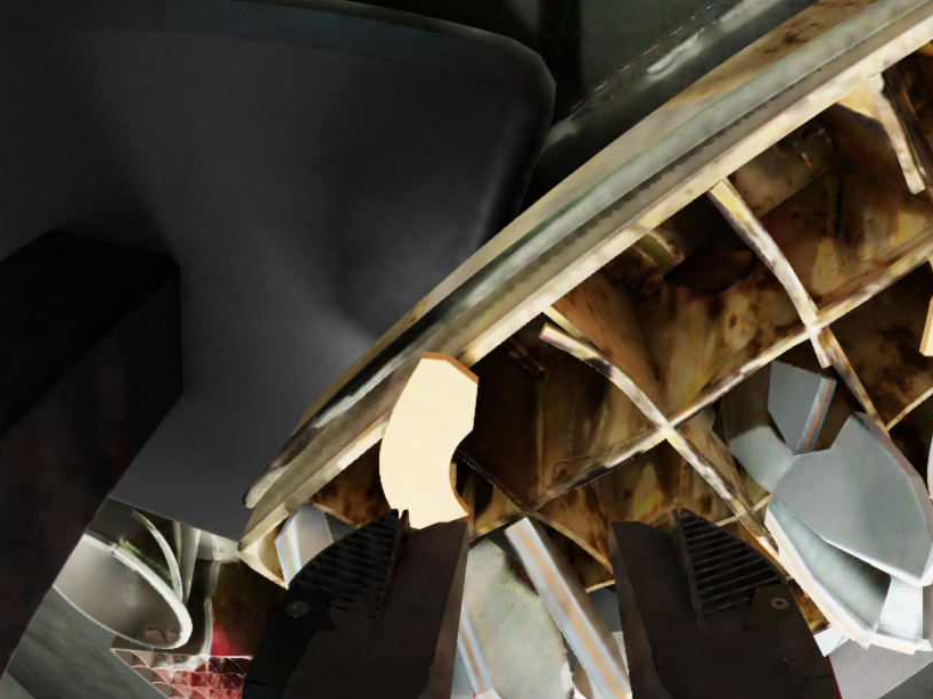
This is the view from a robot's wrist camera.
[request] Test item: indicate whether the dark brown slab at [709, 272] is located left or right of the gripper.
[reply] right
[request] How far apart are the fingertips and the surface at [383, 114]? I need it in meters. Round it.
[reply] 0.30 meters
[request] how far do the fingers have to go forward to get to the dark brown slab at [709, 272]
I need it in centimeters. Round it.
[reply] 12 centimeters
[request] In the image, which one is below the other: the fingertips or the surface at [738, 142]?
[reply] the fingertips
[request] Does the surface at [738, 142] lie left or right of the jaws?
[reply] right
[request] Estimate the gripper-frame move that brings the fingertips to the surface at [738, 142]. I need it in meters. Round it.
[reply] 0.06 meters to the right / 0.12 meters up / 0.02 meters forward
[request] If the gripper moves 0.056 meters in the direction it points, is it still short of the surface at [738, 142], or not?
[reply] no
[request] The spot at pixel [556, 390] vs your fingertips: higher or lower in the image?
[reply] higher
